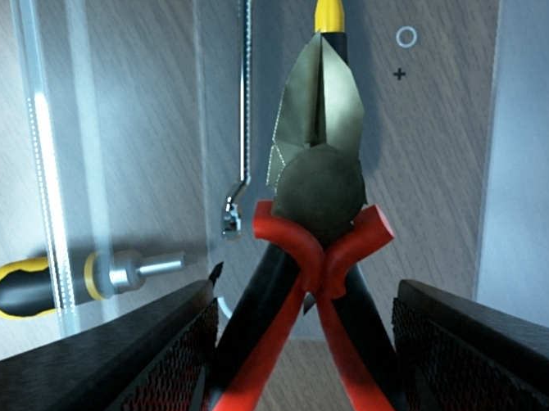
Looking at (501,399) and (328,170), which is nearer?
(501,399)

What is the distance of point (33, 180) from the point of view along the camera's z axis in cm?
25.3

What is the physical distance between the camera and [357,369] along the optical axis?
0.08m

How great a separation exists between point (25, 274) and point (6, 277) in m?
0.01

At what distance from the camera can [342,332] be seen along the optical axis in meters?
0.08

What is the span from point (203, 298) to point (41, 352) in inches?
1.37

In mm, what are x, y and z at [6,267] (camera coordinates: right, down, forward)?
(-145, 33, 245)

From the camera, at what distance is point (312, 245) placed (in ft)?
0.23

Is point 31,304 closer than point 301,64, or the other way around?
point 301,64

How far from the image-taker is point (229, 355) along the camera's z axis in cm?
8.0

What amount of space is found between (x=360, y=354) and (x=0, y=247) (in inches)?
10.19

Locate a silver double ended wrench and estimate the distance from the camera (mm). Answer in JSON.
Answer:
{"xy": [229, 229], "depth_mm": 221}

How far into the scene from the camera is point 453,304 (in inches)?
2.44

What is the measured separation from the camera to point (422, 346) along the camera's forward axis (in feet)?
0.23

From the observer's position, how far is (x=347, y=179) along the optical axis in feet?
0.23

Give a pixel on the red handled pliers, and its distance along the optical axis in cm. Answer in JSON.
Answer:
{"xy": [315, 228], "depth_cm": 7.3}

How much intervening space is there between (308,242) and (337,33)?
0.494ft

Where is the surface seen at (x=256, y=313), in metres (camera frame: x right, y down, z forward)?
(-0.003, 0.019, 0.077)

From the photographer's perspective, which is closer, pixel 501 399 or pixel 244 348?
pixel 501 399
